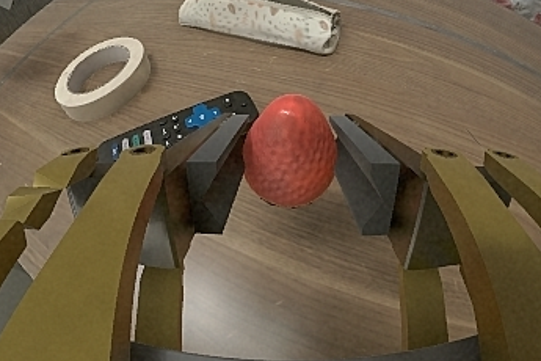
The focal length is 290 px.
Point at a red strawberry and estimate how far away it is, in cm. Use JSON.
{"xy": [284, 160], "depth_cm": 10.2}
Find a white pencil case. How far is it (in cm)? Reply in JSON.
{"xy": [304, 27], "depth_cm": 27.7}
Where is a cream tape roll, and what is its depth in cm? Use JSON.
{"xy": [91, 109], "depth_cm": 24.1}
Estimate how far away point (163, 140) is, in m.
0.211
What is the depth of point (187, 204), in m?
0.067
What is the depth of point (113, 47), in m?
0.286
